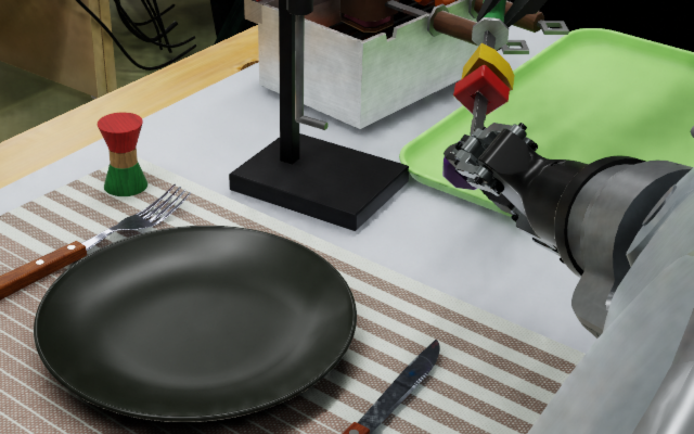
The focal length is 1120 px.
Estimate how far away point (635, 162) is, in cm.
57.2
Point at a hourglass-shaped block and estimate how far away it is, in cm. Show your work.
Pixel: (115, 127)
Opposite edges: (119, 112), (126, 196)
Span in the image = sqrt((126 - 119)^2 + (196 - 112)^2) = 84 px
True span ≈ 6.7 cm
Depth = focal length * true span / span in the image = 1120 * 6.7 / 84 = 89.3 cm
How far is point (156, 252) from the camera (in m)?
0.810
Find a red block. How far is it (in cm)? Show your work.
Pixel: (497, 94)
Opposite edges: (466, 77), (497, 108)
Span in the image = sqrt((497 - 466)^2 + (108 - 77)^2) = 44 px
True span ≈ 3.2 cm
Depth = focal length * true span / span in the image = 1120 * 3.2 / 44 = 81.5 cm
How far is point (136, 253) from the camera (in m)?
0.805
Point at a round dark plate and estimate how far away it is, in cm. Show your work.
Pixel: (254, 326)
Opposite edges: (33, 323), (356, 323)
Span in the image = 356 - 33 = 323 px
True span ≈ 20.9 cm
Depth = focal length * true span / span in the image = 1120 * 20.9 / 323 = 72.5 cm
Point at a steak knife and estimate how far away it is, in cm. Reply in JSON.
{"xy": [388, 405], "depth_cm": 69.2}
